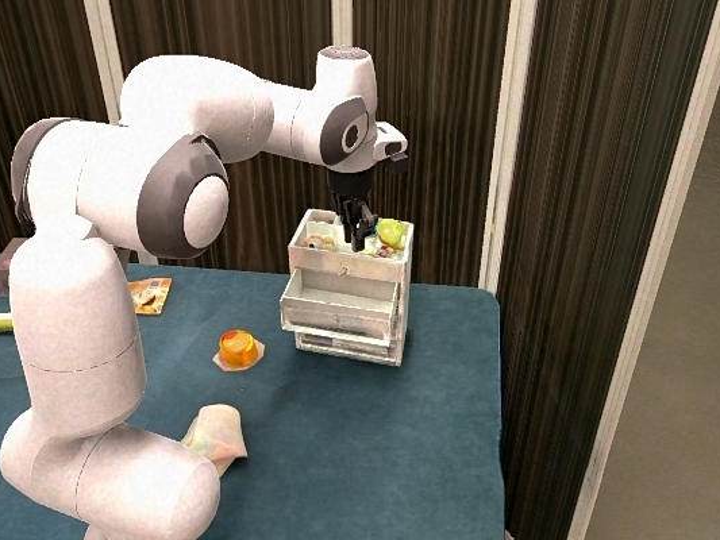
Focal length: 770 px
If you measured from the camera, would pixel (112, 481) or the orange jelly at (231, 351) be closer?
pixel (112, 481)
the depth at pixel (156, 159)?
67.5 cm
depth from camera for pixel (341, 103)
103.3 cm
Compared to pixel (135, 432), how much farther from the lens is pixel (145, 308)?
75.6 cm
